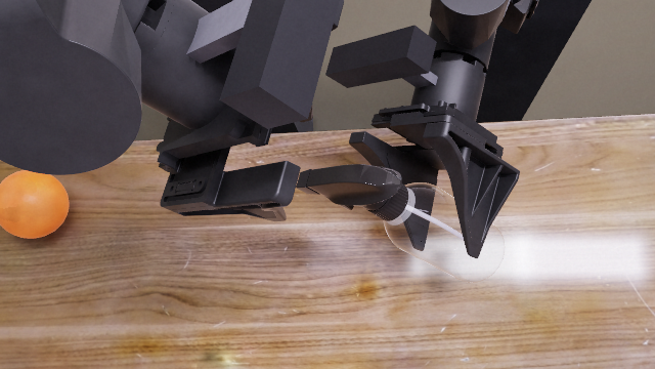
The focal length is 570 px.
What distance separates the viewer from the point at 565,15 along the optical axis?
856 mm

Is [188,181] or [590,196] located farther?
[590,196]

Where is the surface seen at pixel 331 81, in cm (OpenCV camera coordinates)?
(1.0, -29.2, 162.0)

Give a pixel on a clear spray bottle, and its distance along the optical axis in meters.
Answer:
(430, 237), 0.447 meters

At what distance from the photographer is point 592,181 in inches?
23.88

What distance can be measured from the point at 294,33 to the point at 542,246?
1.517 feet

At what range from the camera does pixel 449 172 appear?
445 mm

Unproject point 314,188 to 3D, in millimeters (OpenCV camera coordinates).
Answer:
(-10, 3, 447)

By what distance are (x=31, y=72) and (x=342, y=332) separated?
46.9 centimetres

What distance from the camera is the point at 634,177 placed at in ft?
1.977

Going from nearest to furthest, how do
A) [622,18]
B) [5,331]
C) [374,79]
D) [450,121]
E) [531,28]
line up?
[450,121] < [374,79] < [5,331] < [531,28] < [622,18]

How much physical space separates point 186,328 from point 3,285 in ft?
0.738

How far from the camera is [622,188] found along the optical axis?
60.1cm

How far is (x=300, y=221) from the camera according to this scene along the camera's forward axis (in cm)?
63.1

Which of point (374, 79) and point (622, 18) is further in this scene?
point (622, 18)

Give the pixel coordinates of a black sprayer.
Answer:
(345,181)

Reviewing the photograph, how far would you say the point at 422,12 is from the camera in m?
1.644

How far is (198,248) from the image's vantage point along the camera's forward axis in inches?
25.06

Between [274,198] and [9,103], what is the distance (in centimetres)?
11.8
